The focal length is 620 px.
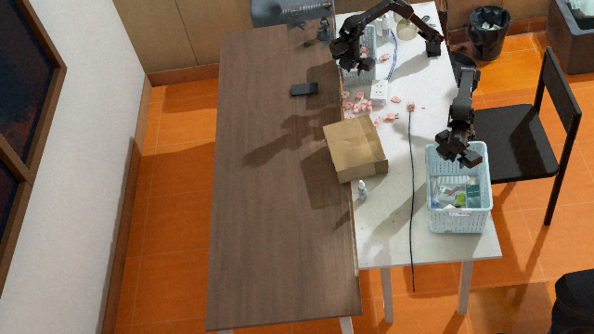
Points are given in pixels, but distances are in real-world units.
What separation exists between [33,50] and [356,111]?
1390 mm

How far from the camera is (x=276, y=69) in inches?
119.34

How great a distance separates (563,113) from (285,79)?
1.245 metres

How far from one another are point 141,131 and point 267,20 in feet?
3.427

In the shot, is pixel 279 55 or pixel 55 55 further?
pixel 279 55

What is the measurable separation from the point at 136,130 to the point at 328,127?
159.8 centimetres

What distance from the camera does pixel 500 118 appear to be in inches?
115.86

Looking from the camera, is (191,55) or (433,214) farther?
(191,55)

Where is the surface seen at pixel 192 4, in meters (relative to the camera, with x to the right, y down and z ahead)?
(-0.619, -0.965, 3.682)

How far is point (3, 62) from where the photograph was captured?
234.5 centimetres

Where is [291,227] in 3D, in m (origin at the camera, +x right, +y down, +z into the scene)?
(-0.020, 0.237, 2.423)

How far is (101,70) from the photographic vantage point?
3.336 m

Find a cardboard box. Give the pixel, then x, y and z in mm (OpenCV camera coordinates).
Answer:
[352, 146], at (222, -84, 2499)

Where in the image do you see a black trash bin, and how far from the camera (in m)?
(490, 46), 3.718 m

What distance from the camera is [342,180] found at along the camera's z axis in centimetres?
248.7

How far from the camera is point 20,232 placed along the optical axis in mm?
2332

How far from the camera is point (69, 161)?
2.808 metres

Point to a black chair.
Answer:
[512, 130]

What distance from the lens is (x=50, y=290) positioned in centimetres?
249.4

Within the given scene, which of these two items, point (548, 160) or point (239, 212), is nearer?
point (239, 212)
